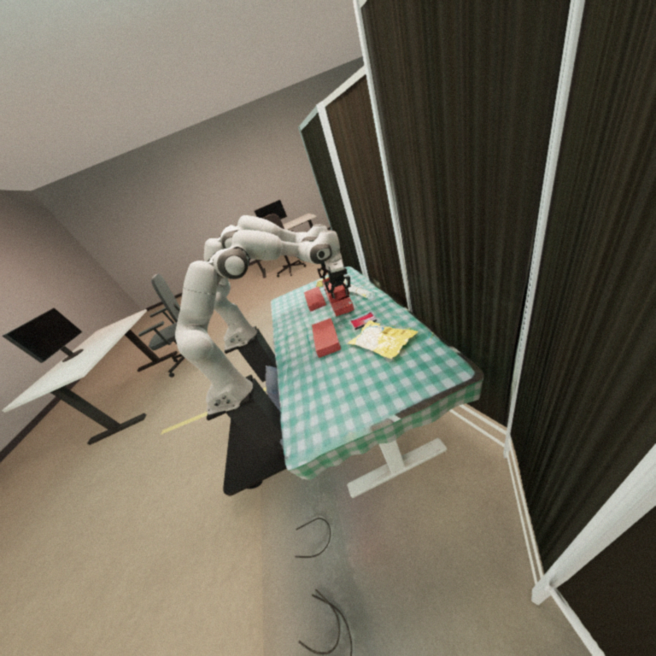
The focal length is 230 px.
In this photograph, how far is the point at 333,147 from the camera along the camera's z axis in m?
1.594

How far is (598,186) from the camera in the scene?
356 millimetres

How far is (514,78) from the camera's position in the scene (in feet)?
1.559

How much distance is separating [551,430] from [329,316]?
3.346 feet

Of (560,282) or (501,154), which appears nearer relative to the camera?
(560,282)

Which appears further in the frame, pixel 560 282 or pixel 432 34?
pixel 432 34

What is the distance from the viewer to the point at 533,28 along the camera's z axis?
425 mm

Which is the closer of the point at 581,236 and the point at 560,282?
the point at 581,236

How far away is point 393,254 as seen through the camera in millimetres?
1741

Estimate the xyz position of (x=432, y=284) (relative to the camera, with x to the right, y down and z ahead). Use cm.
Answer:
(42.8, -18.0, 95.0)

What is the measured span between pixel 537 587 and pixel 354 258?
6.936ft

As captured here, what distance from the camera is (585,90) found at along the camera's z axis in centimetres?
37.1

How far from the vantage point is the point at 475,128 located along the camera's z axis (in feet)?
1.870

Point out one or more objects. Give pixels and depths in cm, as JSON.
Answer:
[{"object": "red brick", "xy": [324, 336], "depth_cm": 114.3}, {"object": "yellow marshmallow bag", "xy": [382, 336], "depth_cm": 100.5}]

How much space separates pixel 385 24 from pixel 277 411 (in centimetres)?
146.8

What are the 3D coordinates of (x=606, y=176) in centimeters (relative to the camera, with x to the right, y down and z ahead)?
(40.4, -22.0, 33.7)

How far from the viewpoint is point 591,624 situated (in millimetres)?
515

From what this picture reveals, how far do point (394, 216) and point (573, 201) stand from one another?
56.1cm
